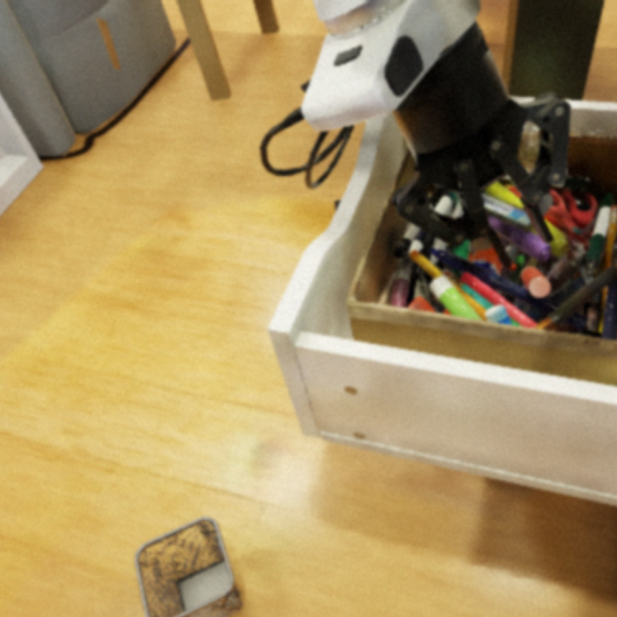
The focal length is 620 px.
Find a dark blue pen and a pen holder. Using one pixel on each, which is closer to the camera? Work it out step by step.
Dark blue pen: at (509, 287), depth ≈ 48.8 cm
Pen holder: at (219, 591), depth ≈ 76.4 cm
Comparison: 48.8 < 76.4
Closer to the camera: dark blue pen
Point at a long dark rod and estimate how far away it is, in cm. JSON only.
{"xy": [578, 301], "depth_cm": 46.4}
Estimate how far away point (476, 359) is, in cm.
44.6
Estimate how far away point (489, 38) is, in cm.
154.0
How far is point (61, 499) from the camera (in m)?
0.870
